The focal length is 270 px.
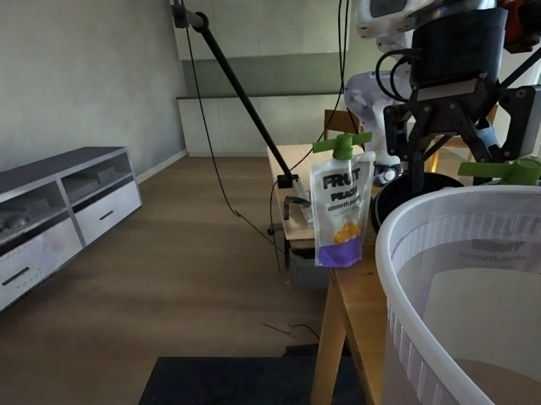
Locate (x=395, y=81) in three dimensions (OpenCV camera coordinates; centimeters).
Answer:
(32.2, -31.1, 69.8)

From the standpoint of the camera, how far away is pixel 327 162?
24.2 centimetres

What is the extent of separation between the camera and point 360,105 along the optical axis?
2.440 ft

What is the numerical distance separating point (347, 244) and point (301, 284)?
1201 millimetres

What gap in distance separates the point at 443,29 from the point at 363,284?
0.235 meters

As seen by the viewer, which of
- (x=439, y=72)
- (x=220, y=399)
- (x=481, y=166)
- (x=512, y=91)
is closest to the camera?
(x=481, y=166)

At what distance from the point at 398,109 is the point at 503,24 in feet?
0.346

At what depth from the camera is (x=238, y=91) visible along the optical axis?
33.63 inches

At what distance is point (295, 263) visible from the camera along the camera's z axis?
4.552ft

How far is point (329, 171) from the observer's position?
246mm

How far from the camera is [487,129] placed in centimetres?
25.6

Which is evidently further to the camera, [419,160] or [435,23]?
[419,160]

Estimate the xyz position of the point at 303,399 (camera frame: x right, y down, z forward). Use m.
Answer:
(0.080, 0.478, 0.658)

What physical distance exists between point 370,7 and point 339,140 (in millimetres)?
126

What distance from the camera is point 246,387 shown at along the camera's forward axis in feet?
2.253

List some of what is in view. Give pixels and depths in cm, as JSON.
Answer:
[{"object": "drink pouch", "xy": [337, 217], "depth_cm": 25.5}]

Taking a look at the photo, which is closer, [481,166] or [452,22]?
[481,166]

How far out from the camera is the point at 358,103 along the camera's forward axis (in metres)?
0.742
